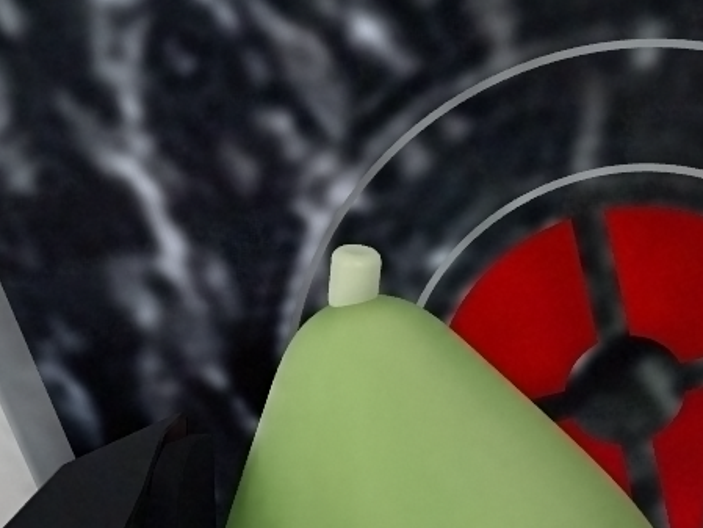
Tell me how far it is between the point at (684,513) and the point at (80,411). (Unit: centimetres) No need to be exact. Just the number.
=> 8
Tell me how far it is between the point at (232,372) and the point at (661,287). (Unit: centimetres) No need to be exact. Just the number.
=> 6
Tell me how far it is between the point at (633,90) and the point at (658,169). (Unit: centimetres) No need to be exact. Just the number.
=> 1
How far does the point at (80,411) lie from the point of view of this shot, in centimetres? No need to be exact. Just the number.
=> 13
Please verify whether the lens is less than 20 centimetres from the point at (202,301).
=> Yes
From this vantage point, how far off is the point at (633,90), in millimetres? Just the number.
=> 111
